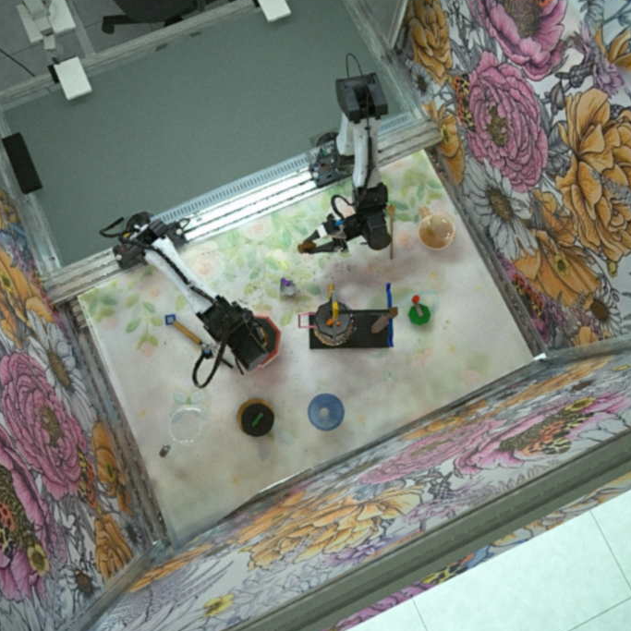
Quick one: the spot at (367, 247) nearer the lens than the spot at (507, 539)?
No.
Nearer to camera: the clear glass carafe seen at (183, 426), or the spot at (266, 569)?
spot at (266, 569)
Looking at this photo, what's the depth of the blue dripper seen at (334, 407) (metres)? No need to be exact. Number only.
1.5
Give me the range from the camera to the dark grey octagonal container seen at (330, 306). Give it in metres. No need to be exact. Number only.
1.4
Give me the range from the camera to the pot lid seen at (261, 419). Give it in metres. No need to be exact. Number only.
1.5
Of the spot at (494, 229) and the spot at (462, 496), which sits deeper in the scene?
spot at (494, 229)
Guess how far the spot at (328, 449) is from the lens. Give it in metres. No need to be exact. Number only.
1.5
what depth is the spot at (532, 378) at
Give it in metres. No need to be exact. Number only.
1.6
